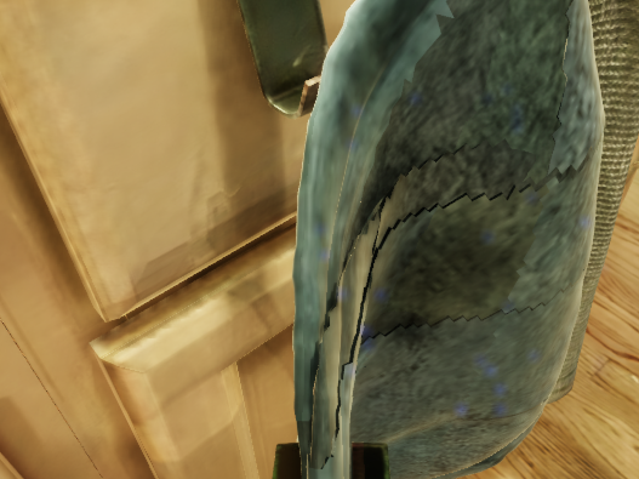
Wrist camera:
Need depth of point (x=588, y=154) from the camera. (in inches) No need to be exact. -> 5 in
Need depth of point (x=93, y=393) from the camera. (in inches) No need to be exact. -> 11 in
Need depth of point (x=426, y=404) from the camera. (in inches) No need to be exact. -> 8 in
Need depth of point (x=491, y=302) from the camera. (in inches) No need to be exact. -> 6 in
Need depth of point (x=235, y=456) from the camera. (in inches) No need to be exact. -> 14 in
